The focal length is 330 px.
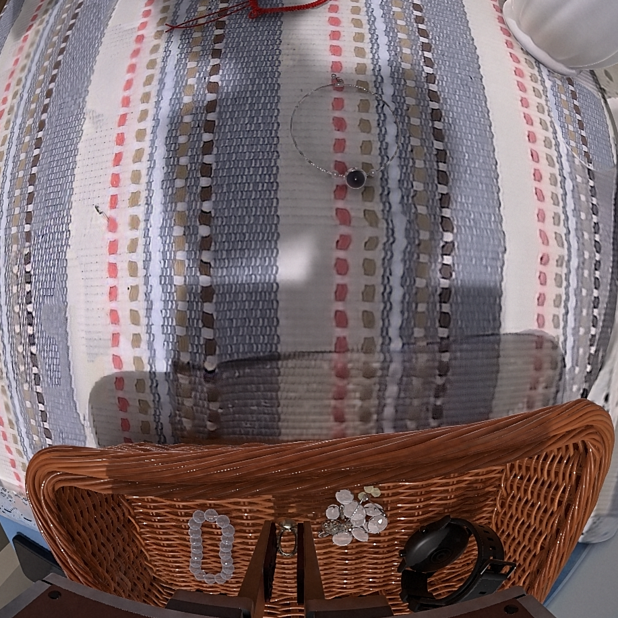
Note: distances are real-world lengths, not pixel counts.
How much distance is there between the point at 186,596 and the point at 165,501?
0.108 metres

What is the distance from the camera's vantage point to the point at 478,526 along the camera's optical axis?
14.4 cm

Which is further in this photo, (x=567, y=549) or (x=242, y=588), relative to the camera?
(x=567, y=549)

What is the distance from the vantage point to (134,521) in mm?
162

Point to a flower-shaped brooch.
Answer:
[355, 515]

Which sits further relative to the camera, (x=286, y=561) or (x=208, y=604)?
(x=286, y=561)

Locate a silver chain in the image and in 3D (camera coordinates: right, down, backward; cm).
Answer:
(356, 175), at (2.3, -6.4, -15.1)

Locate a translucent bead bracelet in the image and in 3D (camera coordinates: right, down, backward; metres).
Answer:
[227,575], at (-0.052, 0.171, -0.162)

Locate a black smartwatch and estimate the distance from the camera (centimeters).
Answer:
[435,546], 15.7 centimeters

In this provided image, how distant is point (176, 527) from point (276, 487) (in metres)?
0.116

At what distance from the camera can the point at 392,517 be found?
6.62 inches

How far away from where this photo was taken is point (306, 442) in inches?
4.60

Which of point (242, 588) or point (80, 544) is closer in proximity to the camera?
point (242, 588)

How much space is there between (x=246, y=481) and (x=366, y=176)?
0.480ft

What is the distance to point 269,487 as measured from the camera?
0.107 metres

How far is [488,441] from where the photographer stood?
104mm

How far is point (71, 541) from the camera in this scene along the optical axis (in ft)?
0.355

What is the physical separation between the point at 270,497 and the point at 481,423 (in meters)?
0.119

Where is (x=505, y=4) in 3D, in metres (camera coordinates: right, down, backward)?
(0.149, -0.230, -0.143)

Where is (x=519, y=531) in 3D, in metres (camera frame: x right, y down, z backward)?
(0.141, 0.146, -0.154)

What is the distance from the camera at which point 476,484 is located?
168mm
